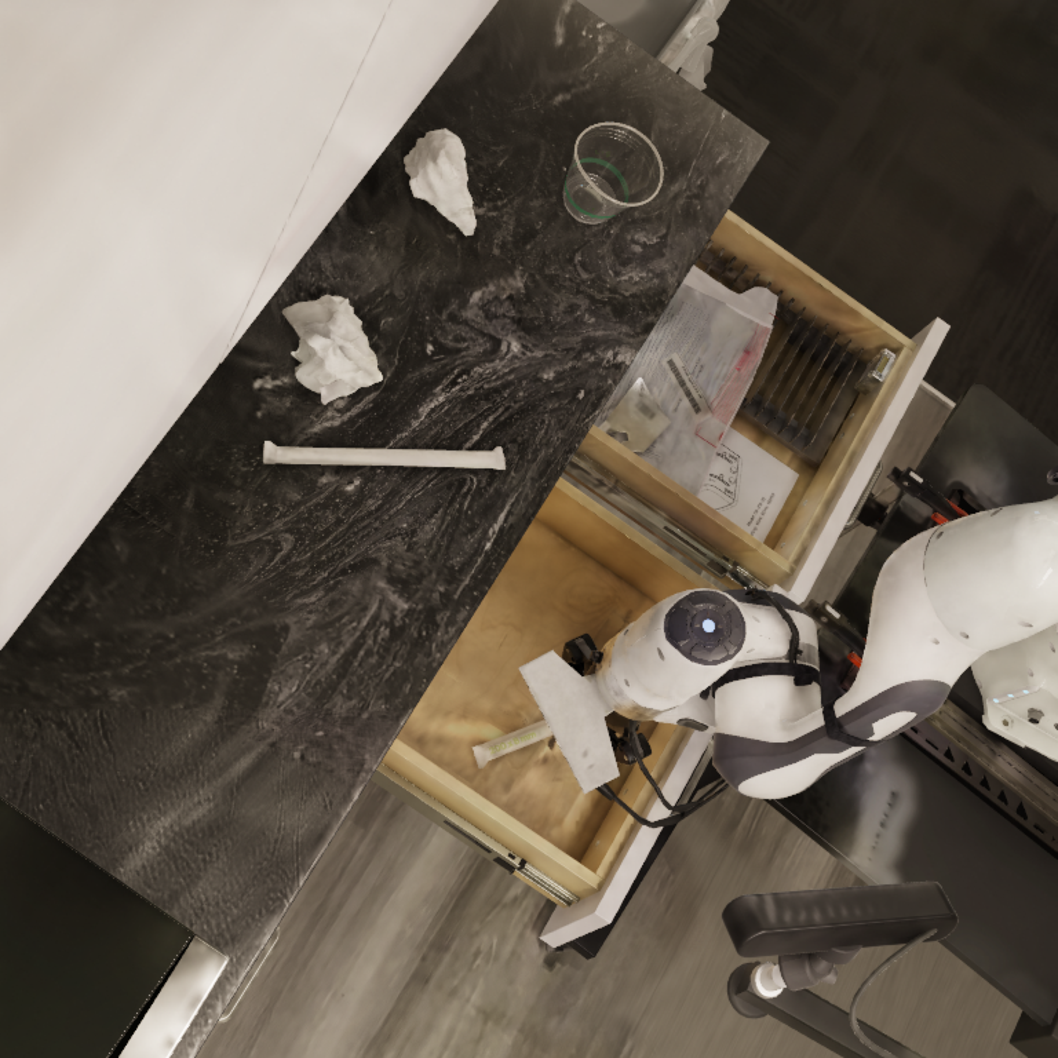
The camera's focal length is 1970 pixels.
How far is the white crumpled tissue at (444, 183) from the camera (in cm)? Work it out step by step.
True span ~ 5.8 cm
Edge pixels: (411, 189), (468, 180)
Span in the image = sqrt((468 - 411)**2 + (189 - 180)**2) = 58 px
Depth = focal length * true span / span in the image = 1970 * 5.8 / 58 = 197.0 cm
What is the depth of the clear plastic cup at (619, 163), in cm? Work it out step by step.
True span ~ 10.4 cm
Edge pixels: (563, 189), (655, 147)
Span in the image = sqrt((655 - 563)**2 + (189 - 147)**2) = 101 px
Depth = focal length * true span / span in the image = 1970 * 10.4 / 101 = 202.9 cm
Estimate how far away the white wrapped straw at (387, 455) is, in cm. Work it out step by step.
True span ~ 23.7 cm
Edge pixels: (263, 452), (504, 458)
Span in the image = sqrt((504 - 263)**2 + (458 - 452)**2) = 241 px
Depth = focal length * true span / span in the image = 1970 * 23.7 / 241 = 193.7 cm
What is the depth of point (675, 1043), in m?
2.71
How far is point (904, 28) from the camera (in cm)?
348.2
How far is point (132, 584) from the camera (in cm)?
176.7
